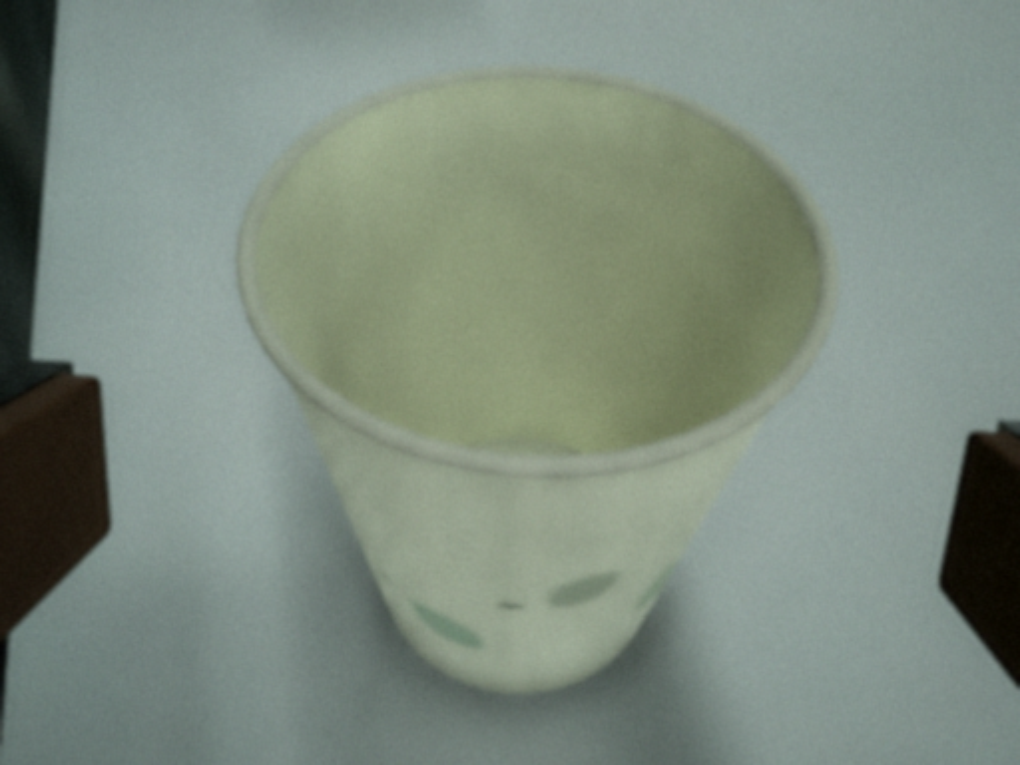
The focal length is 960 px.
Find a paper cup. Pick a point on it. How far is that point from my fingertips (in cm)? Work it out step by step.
Where the fingertips would meet: pixel (525, 481), depth: about 8.4 cm
Paper cup: pixel (514, 224), depth: about 16.1 cm
Forward = object depth - fingertip depth = 16.1 - 8.4 = 7.7 cm
Right of the fingertips: about 0.0 cm
Down from the fingertips: about -3.5 cm
Total distance = sqrt(forward^2 + right^2 + down^2) = sqrt(7.7^2 + 0.0^2 + (-3.5)^2) = 8.5 cm
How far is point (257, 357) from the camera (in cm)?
21.6
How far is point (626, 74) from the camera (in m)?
0.294
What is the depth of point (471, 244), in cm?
16.2
